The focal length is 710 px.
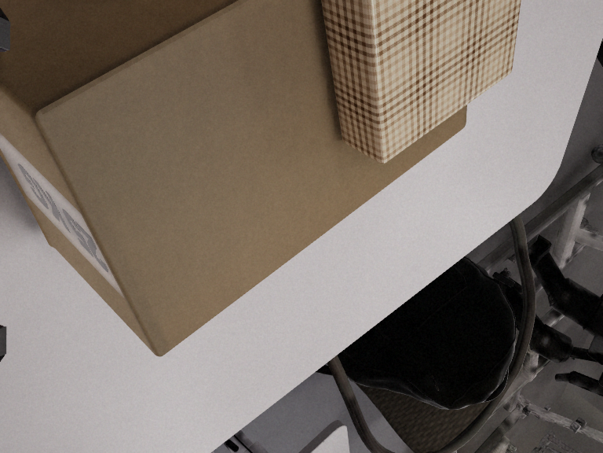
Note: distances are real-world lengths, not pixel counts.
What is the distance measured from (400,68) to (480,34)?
2.05 inches

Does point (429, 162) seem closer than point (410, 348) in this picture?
Yes

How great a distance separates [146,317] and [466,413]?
146.3 centimetres

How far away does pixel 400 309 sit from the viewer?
1.426 m

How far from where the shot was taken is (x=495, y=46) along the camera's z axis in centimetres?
33.0

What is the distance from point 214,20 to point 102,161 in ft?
0.210

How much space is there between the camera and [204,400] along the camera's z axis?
616mm

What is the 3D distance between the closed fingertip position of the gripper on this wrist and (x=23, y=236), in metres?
0.237

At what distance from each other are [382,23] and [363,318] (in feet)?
1.688

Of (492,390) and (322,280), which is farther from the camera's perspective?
(492,390)

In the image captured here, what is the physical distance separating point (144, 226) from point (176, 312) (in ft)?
0.177

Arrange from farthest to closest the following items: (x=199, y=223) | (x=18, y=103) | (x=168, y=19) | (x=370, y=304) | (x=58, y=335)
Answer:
(x=370, y=304)
(x=58, y=335)
(x=199, y=223)
(x=168, y=19)
(x=18, y=103)

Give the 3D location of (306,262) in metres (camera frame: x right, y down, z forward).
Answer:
(0.004, 0.031, 0.605)

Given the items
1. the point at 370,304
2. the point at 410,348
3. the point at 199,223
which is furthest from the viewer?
the point at 410,348

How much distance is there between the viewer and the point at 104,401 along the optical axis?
1.698 ft

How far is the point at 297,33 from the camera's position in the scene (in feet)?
0.926

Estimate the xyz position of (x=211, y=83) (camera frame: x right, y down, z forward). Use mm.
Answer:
(-34, -53, 265)

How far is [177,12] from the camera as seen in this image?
254 mm

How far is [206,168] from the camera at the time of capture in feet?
0.934

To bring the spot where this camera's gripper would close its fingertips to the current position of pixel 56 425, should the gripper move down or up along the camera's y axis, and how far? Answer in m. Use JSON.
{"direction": "down", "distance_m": 0.147}

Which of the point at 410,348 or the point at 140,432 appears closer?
the point at 140,432

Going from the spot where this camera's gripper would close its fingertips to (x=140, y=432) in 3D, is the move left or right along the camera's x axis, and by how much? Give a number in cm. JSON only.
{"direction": "left", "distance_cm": 5.4}

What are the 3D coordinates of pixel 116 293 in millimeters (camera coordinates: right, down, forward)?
(-80, 29, 305)

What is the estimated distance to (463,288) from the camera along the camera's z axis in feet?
4.786

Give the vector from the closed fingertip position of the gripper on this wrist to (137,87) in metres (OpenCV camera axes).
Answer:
(0.020, -0.039, 0.084)

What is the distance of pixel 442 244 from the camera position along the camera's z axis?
785mm

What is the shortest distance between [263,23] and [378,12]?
0.143 feet
